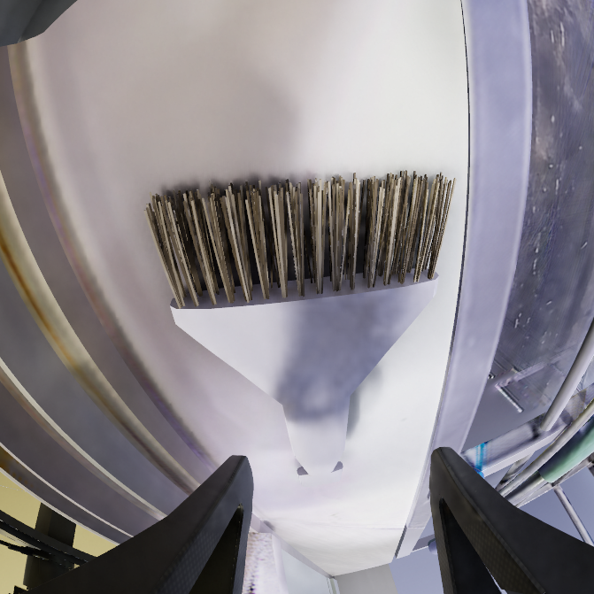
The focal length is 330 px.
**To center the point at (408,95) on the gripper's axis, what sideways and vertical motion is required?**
The alignment correction needed for the point at (408,95) in the gripper's own frame is 0.6 inches to the right and 4.0 inches up.

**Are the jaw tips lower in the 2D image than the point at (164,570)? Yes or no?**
No.

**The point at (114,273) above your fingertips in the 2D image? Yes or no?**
Yes.

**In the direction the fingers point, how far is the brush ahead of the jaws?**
About 0.7 inches.

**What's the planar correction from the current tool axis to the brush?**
About 0.2 inches to the left and 1.1 inches up.

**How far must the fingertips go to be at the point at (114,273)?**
The point at (114,273) is 3.4 inches away.

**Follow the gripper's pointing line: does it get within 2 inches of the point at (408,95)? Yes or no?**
no

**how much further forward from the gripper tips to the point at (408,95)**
0.7 inches.

